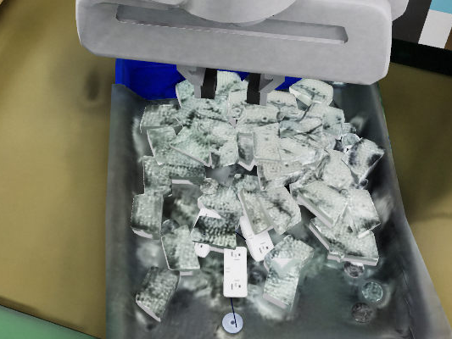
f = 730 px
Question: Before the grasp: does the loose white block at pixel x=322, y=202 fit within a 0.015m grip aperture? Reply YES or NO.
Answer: NO

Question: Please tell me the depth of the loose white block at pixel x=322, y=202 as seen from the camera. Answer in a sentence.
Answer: It's about 0.592m away.

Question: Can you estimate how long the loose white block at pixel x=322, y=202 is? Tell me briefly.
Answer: Looks like 0.038m.

